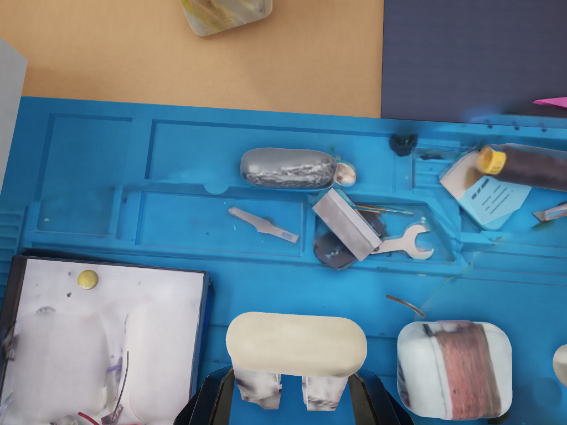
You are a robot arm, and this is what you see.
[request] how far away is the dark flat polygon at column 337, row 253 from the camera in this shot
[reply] Looks like 0.190 m.
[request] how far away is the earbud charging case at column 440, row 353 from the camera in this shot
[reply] Looks like 0.164 m.
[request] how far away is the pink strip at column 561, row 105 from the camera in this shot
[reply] Looks like 0.205 m.
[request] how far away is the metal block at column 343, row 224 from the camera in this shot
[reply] Looks like 0.187 m.
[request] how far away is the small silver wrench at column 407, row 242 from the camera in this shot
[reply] Looks like 0.194 m.
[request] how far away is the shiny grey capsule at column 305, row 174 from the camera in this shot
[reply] Looks like 0.184 m.
